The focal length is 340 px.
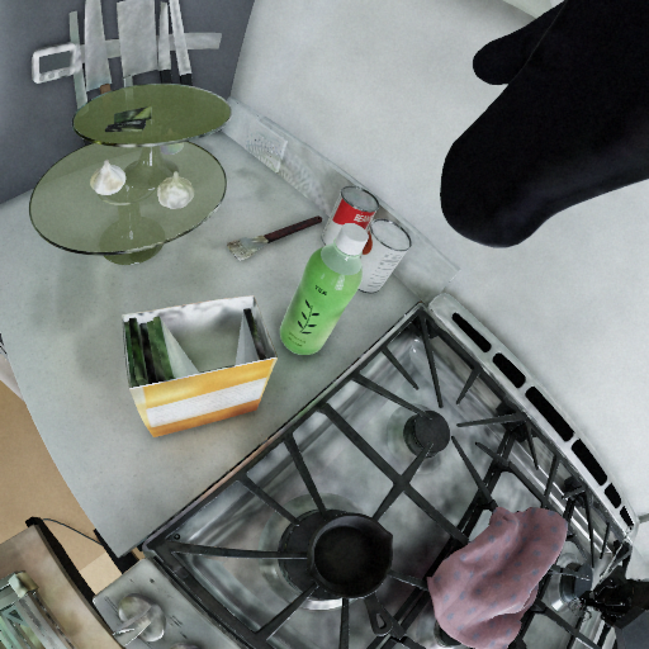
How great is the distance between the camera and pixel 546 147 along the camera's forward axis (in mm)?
136

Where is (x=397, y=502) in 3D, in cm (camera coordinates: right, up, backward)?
(10.3, -25.2, -42.5)

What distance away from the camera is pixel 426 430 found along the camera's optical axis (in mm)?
460

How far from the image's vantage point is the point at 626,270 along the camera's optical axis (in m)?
0.352

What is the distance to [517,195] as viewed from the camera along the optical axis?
0.533 ft

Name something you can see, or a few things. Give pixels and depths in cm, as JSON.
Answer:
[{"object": "small black pan", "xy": [345, 558], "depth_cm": 29.7}, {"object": "orange box", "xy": [202, 334], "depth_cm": 34.6}, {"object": "green bottle", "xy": [306, 328], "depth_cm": 41.7}, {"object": "pink towel", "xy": [483, 593], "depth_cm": 29.2}, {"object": "green glass cake stand", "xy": [198, 112], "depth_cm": 37.8}]

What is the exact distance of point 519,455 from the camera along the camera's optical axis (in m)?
0.522

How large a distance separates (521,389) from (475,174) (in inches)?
17.51

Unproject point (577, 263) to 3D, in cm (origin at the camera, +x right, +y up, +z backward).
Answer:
(38.4, 9.3, -40.7)

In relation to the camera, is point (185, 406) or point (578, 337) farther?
point (578, 337)

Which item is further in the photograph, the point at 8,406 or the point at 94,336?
the point at 8,406

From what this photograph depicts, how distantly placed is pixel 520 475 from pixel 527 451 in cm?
10.4

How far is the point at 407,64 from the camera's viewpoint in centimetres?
41.8

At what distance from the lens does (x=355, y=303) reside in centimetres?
56.5

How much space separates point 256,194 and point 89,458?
0.558 meters

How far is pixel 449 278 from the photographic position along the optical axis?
563 mm

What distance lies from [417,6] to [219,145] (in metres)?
0.548
